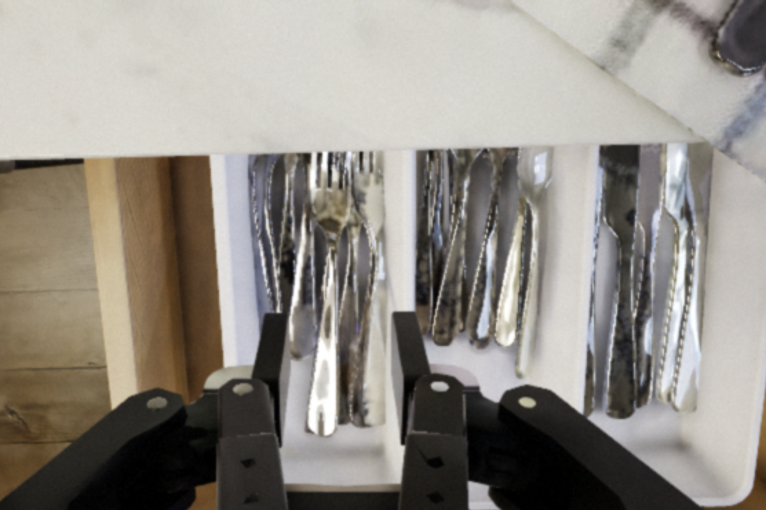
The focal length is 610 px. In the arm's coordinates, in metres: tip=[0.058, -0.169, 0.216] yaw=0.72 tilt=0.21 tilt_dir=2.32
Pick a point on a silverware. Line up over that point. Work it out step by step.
Silverware: at (646, 288)
Where the gripper would land: (338, 247)
Gap right in the picture ≈ 0.181 m
Gap up in the picture ≈ -0.024 m
Picture right, in the arm's axes = (cos(yaw), sin(yaw)) = (cos(0.72), sin(0.72)) = (0.752, 0.659)
Picture up, in the arm's axes = (-sin(yaw), cos(yaw)) = (-0.659, 0.752)
Move = gap right × picture right + gap up × picture up = 0.181 × (0.752, 0.659) + (-0.024) × (-0.659, 0.752) = (0.152, 0.101) m
Goal = tip + move = (0.058, -0.169) + (0.152, 0.101) = (0.210, -0.068) m
Length of the move = √(0.152² + 0.101²) = 0.182 m
Lined up to begin with (within 0.02 m)? 0.182 ≥ 0.02, so no
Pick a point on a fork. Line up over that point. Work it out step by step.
Fork: at (324, 372)
Where the gripper would land: (338, 247)
Gap right in the picture ≈ -0.009 m
Gap up in the picture ≈ -0.074 m
Picture right, in the arm's axes = (cos(yaw), sin(yaw)) = (cos(0.72), sin(0.72)) = (0.752, 0.659)
Picture up, in the arm's axes = (-sin(yaw), cos(yaw)) = (-0.659, 0.752)
Move = gap right × picture right + gap up × picture up = -0.009 × (0.752, 0.659) + (-0.074) × (-0.659, 0.752) = (0.042, -0.062) m
Goal = tip + move = (0.058, -0.169) + (0.042, -0.062) = (0.100, -0.231) m
Length of the move = √(0.042² + (-0.062)²) = 0.075 m
Lined up to begin with (within 0.02 m)? 0.075 ≥ 0.02, so no
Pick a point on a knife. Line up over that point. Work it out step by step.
Knife: at (693, 196)
Where the gripper would land: (338, 247)
Gap right in the picture ≈ 0.201 m
Gap up in the picture ≈ 0.029 m
Picture right, in the arm's axes = (cos(yaw), sin(yaw)) = (cos(0.72), sin(0.72)) = (0.752, 0.659)
Picture up, in the arm's axes = (-sin(yaw), cos(yaw)) = (-0.659, 0.752)
Move = gap right × picture right + gap up × picture up = 0.201 × (0.752, 0.659) + 0.029 × (-0.659, 0.752) = (0.132, 0.154) m
Goal = tip + move = (0.058, -0.169) + (0.132, 0.154) = (0.190, -0.015) m
Length of the move = √(0.132² + 0.154²) = 0.203 m
Lined up to begin with (within 0.02 m)? 0.203 ≥ 0.02, so no
